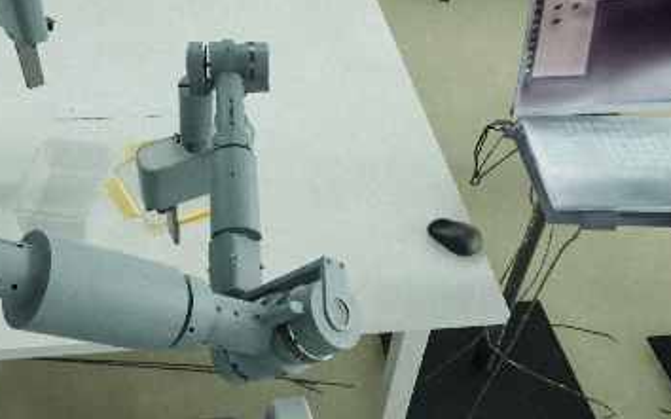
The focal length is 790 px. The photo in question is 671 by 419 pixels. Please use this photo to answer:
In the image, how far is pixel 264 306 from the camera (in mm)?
710

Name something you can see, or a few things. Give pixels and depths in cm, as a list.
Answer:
- laptop (613, 54): 136.3 cm

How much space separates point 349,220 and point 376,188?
10.4 centimetres

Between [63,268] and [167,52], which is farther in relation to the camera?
[167,52]

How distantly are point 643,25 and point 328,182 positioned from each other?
0.580 meters

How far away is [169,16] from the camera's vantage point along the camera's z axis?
1857 millimetres

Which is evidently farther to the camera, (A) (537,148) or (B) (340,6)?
(B) (340,6)

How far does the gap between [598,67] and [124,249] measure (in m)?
0.843

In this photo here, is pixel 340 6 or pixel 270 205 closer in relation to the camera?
pixel 270 205

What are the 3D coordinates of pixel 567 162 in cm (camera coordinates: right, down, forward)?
(37.4, -7.5, 132.4)

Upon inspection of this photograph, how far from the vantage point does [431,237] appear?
4.531 ft

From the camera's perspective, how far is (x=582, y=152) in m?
1.347

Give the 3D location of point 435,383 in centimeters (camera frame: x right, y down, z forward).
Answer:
(25.1, 44.5, 201.8)

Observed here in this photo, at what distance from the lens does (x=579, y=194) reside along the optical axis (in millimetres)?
1271

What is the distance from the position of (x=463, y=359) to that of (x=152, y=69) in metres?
1.079

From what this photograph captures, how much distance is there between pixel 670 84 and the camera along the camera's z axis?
4.622ft

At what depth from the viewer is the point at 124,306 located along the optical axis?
0.570 m

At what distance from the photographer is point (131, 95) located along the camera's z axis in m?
1.611
